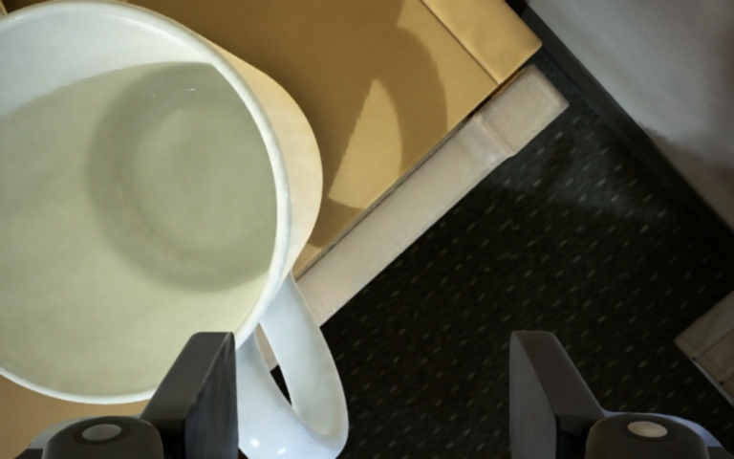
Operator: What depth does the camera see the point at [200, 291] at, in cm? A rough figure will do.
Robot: 27cm
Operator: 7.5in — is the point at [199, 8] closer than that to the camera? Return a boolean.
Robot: False
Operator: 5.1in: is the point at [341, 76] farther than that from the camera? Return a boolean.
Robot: True
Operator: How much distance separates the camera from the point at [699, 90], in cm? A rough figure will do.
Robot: 57cm
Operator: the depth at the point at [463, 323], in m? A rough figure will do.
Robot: 1.03m
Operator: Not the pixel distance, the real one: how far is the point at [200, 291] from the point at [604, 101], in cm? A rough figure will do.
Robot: 72cm
